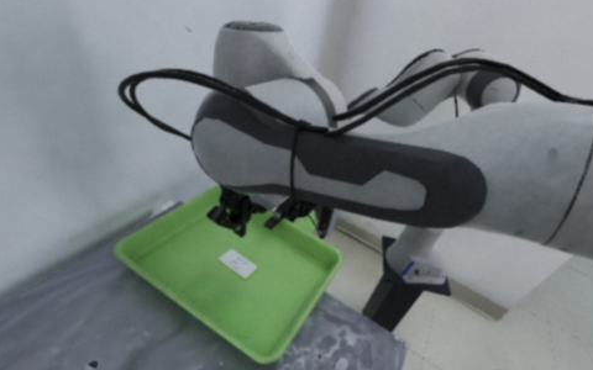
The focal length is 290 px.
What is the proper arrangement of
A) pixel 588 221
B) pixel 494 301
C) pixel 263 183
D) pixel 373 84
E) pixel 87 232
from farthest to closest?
pixel 494 301 > pixel 373 84 > pixel 87 232 > pixel 263 183 > pixel 588 221

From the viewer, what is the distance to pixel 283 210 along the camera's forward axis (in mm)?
667

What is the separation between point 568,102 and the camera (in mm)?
187

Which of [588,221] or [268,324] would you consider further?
[268,324]

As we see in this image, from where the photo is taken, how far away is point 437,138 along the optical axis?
186 mm

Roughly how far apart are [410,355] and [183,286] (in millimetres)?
1117

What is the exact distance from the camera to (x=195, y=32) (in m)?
0.610

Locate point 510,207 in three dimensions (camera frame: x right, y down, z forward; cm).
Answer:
(14.7, 1.6, 17.9)

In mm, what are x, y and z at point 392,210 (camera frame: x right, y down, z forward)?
(71, 18, 203)

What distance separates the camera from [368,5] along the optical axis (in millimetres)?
1077

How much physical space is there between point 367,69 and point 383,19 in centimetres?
19.5

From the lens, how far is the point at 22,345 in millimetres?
480

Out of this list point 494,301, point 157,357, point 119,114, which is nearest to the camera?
point 157,357

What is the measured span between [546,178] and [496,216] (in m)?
0.039

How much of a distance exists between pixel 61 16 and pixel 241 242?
1.535 ft

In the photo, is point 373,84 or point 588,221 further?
point 373,84

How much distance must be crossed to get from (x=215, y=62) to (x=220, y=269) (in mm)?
409

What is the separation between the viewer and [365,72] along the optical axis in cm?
120.2

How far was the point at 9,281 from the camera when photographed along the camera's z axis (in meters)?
0.557

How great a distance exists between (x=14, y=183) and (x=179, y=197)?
340mm

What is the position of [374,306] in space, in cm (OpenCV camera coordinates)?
(33.7, 50.7, 117.5)

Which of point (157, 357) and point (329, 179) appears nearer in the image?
point (329, 179)

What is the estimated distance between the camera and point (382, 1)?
1.044 m
